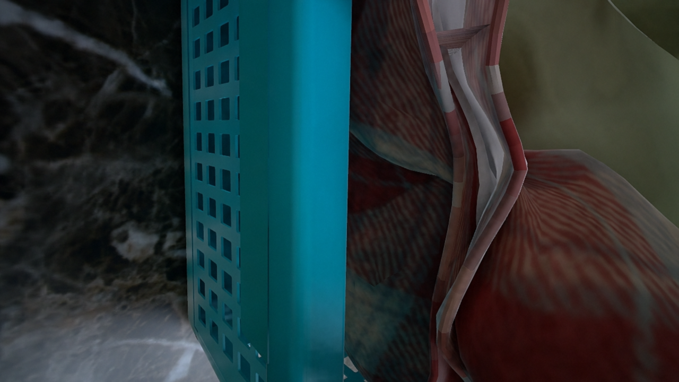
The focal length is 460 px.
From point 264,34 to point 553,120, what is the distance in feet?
0.400

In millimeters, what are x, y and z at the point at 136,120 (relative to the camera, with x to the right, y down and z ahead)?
(-71, -25, 162)

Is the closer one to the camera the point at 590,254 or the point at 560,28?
the point at 590,254

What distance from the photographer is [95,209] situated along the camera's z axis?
6.07 inches

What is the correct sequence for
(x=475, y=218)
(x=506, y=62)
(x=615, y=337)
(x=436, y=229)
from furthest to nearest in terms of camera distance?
(x=506, y=62) → (x=436, y=229) → (x=475, y=218) → (x=615, y=337)

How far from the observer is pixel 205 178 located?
15.2cm

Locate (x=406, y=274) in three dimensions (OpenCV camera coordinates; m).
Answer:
(0.020, 0.025, 0.140)

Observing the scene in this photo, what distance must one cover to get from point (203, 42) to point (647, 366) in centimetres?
13.8

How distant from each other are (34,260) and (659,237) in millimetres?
162

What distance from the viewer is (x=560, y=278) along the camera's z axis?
0.230ft

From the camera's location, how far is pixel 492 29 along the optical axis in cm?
6.7

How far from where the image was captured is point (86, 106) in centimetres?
14.9

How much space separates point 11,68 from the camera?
0.436ft

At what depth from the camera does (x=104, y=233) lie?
157 mm

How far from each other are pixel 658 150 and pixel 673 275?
0.307 ft

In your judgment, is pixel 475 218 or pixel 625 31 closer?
pixel 475 218

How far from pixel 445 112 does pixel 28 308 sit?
0.458ft

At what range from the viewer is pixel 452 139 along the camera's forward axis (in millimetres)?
80

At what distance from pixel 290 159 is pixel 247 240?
0.063 ft

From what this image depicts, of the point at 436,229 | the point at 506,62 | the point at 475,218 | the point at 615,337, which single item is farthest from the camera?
the point at 506,62

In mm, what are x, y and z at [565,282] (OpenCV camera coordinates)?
(34, 14, 70)

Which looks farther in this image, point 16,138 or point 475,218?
point 16,138

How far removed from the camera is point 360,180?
143mm
